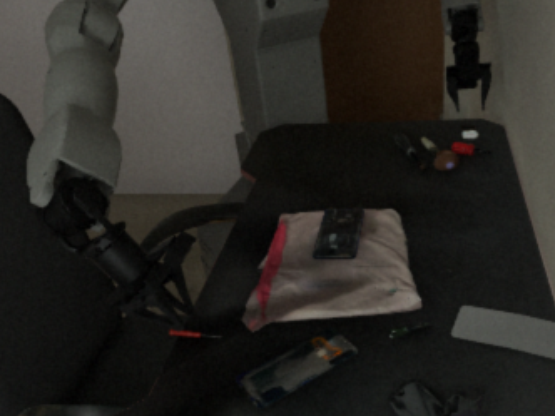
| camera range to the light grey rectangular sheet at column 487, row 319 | 82 centimetres |
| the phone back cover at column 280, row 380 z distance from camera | 79 centimetres |
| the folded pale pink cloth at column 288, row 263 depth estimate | 101 centimetres |
